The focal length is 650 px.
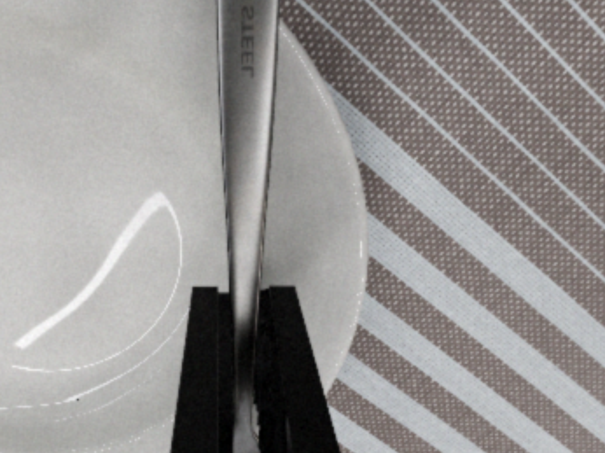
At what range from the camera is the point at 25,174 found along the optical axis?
188mm

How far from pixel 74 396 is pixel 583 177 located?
18.8cm

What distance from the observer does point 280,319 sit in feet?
0.492

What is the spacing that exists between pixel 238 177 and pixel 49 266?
0.303ft

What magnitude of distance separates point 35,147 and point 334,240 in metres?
0.092

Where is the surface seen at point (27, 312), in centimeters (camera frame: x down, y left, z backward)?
(2.9, 9.2, -20.7)

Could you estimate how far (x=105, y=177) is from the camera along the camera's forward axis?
7.56 inches

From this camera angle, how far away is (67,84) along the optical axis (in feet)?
0.591

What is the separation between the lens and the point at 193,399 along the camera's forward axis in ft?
0.401

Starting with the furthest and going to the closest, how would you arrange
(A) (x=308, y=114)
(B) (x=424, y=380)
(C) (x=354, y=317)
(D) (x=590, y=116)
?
(B) (x=424, y=380)
(D) (x=590, y=116)
(C) (x=354, y=317)
(A) (x=308, y=114)

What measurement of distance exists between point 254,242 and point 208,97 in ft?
0.147

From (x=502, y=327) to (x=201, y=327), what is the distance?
142mm

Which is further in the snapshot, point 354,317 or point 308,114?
point 354,317

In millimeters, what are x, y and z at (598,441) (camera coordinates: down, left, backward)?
(87, -118, -278)

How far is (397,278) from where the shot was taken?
234 mm

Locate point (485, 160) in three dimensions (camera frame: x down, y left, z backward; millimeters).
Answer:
(-21, -58, -220)

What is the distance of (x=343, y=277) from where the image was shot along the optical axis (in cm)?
18.9

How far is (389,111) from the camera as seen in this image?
20.9cm

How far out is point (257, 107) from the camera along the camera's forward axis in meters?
0.138

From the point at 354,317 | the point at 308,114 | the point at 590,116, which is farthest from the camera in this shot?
the point at 590,116

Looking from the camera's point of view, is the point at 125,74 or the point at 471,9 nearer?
the point at 125,74

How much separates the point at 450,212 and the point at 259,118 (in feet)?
0.350

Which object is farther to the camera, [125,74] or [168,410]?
[168,410]
